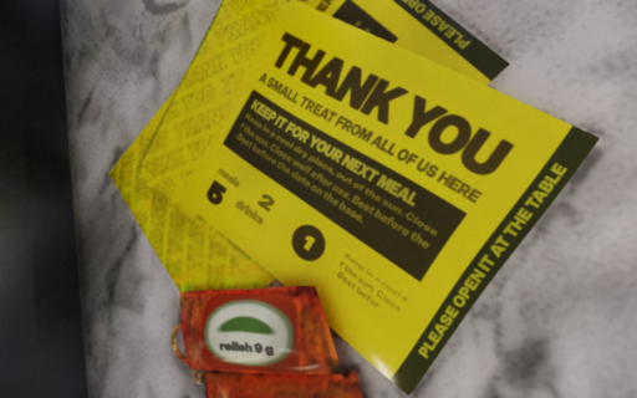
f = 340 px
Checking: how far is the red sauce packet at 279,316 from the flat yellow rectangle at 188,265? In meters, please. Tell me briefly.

Around 0.052 m, point to point.

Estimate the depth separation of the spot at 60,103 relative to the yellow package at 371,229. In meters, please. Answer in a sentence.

It's 0.066 m farther away.

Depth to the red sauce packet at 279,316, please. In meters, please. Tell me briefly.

Depth: 0.124 m.

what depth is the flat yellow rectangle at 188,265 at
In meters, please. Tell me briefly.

0.150 m or so.

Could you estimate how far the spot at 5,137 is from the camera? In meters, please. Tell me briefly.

0.158 m.

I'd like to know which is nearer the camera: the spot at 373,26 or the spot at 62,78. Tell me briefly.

the spot at 373,26

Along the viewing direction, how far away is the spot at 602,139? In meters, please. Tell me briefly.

0.100 m or so.

